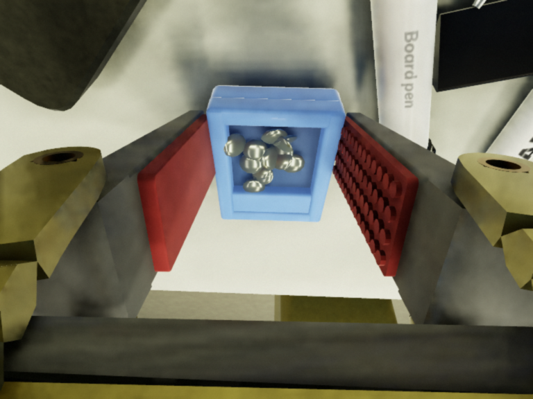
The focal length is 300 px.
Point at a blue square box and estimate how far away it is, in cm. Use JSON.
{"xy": [282, 179], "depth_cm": 11.1}
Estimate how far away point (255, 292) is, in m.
0.23
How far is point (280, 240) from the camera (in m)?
0.18
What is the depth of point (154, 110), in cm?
11.6
